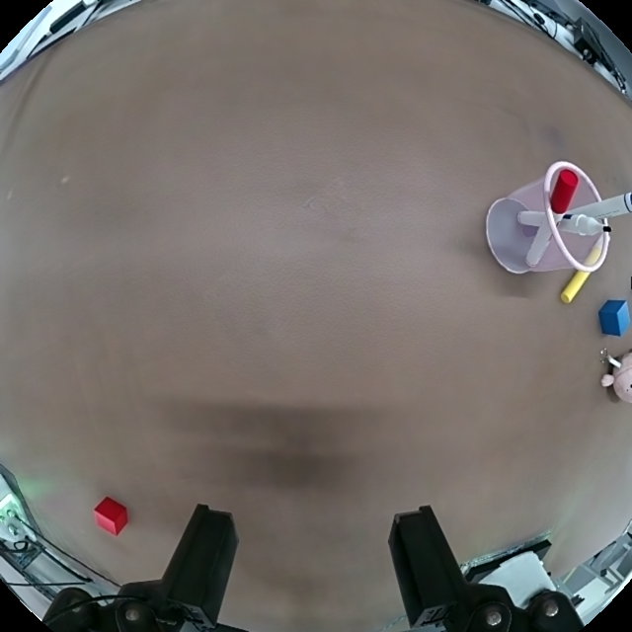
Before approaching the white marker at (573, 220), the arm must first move 0.187 metres to the right and 0.149 metres up.
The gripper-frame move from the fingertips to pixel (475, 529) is 0.216 metres to the right, 0.221 metres down and 0.133 metres forward.
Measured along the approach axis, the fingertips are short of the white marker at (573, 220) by 0.054 metres.
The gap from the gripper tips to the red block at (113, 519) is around 0.330 metres.
